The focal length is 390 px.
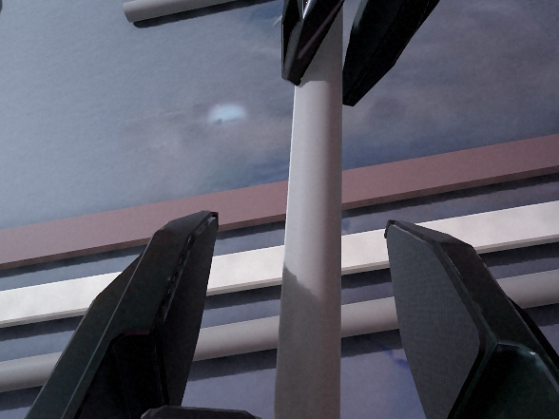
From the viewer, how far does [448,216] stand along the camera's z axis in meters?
0.229

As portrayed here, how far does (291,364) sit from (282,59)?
9.3 cm

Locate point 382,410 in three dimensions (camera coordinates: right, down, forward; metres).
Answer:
(0.050, 0.098, 0.191)

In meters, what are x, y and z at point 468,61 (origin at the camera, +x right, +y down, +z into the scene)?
(0.132, -0.104, 0.275)

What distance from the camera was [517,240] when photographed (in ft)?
0.677

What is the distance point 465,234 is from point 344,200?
6.7 centimetres

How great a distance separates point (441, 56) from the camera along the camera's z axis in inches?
11.03

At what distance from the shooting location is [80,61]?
0.330 metres

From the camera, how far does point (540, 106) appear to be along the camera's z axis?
25.2cm

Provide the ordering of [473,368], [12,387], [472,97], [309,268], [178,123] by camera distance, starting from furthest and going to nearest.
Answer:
[178,123] > [472,97] > [12,387] > [309,268] > [473,368]

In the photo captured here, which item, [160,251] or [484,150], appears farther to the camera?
[484,150]

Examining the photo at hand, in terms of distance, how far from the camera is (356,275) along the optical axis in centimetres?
22.1

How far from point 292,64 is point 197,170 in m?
0.158

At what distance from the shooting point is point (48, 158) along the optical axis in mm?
288

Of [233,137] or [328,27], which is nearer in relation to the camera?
[328,27]

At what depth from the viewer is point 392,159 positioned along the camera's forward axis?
0.250m
